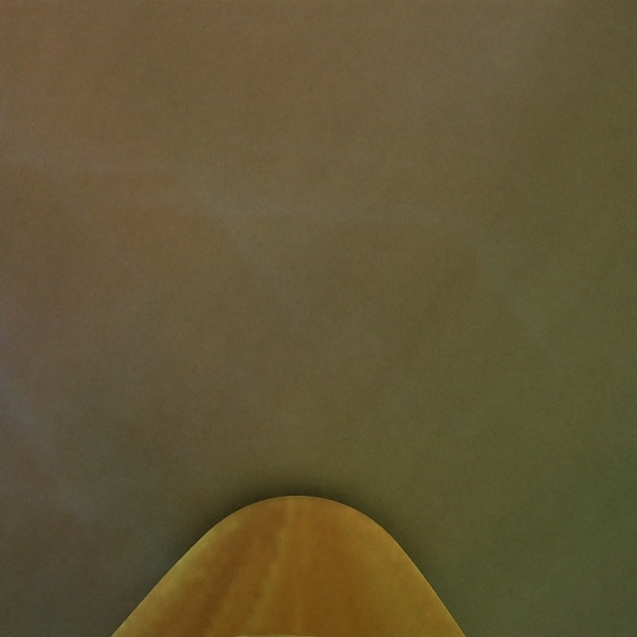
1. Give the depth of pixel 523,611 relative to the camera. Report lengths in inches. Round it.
6
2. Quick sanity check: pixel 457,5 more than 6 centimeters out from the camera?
Yes
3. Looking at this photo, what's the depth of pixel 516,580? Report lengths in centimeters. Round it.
16
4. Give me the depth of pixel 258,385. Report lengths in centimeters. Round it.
15
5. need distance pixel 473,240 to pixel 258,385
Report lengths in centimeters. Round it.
6
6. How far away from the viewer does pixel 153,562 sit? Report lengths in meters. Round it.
0.16
